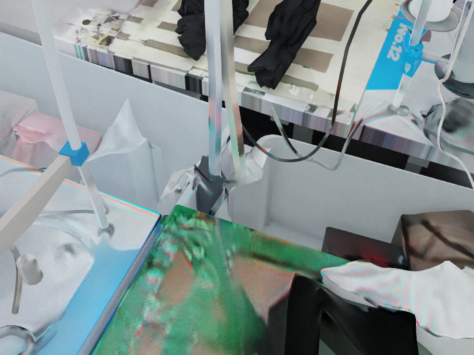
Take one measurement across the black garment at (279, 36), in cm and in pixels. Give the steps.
Actual span ~ 8.6 cm
Endpoints: (266, 28), (299, 49)
Span in the image = sqrt((299 - 266)**2 + (49 - 28)**2) = 39 px
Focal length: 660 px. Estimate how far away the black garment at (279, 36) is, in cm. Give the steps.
Distance from the camera = focal length * actual span / span in the image = 660 * 8.6 / 39 = 145.5 cm
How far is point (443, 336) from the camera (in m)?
1.070
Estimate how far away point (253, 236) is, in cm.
123.0
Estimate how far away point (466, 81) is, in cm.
125.3
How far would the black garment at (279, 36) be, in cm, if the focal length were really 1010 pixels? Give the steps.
Distance from the camera = focal length * actual span / span in the image = 1010 * 8.6 / 39 = 222.7 cm
